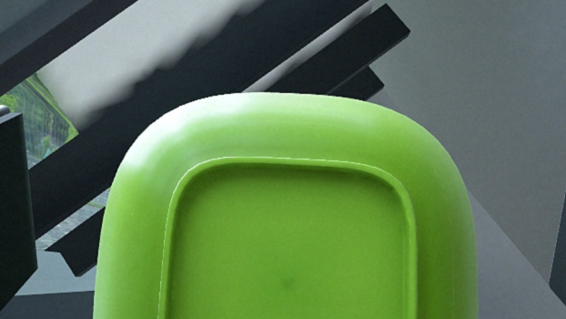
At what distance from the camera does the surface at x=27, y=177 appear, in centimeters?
It's roughly 9.3 cm from the lens.

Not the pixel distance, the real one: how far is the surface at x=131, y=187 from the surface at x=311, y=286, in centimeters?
The distance is about 4.3 cm.

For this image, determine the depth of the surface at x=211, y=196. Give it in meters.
About 0.113 m.

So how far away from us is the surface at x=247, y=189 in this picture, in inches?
4.5 in.

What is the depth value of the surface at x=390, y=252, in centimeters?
Maybe 11.2 cm.

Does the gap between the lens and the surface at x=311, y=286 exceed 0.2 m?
no

